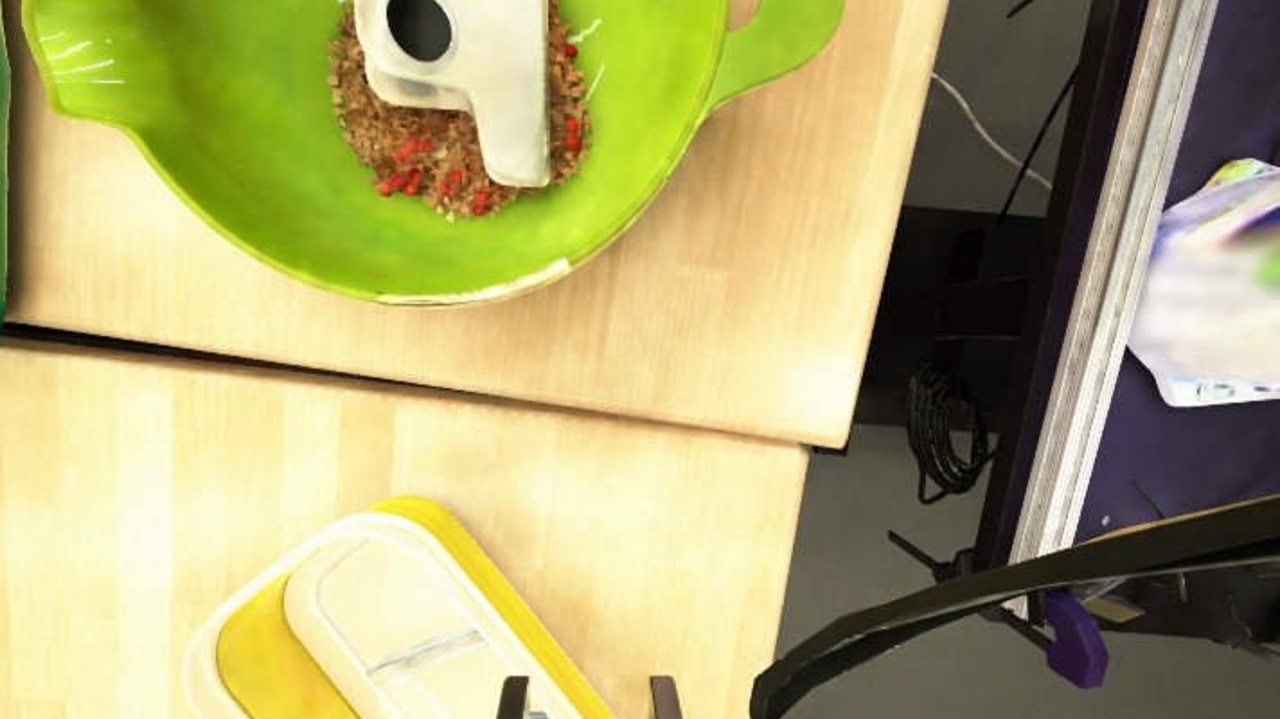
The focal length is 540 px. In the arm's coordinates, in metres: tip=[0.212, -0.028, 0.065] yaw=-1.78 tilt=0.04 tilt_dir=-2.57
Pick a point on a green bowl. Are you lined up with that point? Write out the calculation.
Green bowl: at (168, 20)
Going straight down, the gripper lands at: (582, 530)
Gap right in the picture: about -0.139 m
Gap up in the picture: about 0.203 m
Picture right, in the arm's axes = (cos(yaw), sin(yaw)) = (cos(-1.78), sin(-1.78)) = (-0.208, -0.978)
Picture up, in the arm's axes = (-sin(yaw), cos(yaw)) = (0.978, -0.208)
Move = gap right * picture right + gap up * picture up = -0.139 * (-0.208, -0.978) + 0.203 * (0.978, -0.208) = (0.227, 0.094) m
Goal = tip + move = (0.212, -0.028) + (0.227, 0.094) = (0.439, 0.066) m
Length of the move = sqrt(0.227^2 + 0.094^2) = 0.246 m
Lined up (within 0.02 m)? 0.246 >= 0.02, so no
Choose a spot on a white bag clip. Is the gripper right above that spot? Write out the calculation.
White bag clip: at (477, 58)
Going straight down, the gripper lands at: (582, 530)
Gap right in the picture: about -0.039 m
Gap up in the picture: about 0.197 m
Picture right, in the arm's axes = (cos(yaw), sin(yaw)) = (cos(-1.78), sin(-1.78)) = (-0.208, -0.978)
Picture up, in the arm's axes = (-sin(yaw), cos(yaw)) = (0.978, -0.208)
Move = gap right * picture right + gap up * picture up = -0.039 * (-0.208, -0.978) + 0.197 * (0.978, -0.208) = (0.201, -0.003) m
Goal = tip + move = (0.212, -0.028) + (0.201, -0.003) = (0.413, -0.031) m
Length of the move = sqrt(0.201^2 + (-0.003)^2) = 0.201 m
Lined up (within 0.02 m)? 0.201 >= 0.02, so no
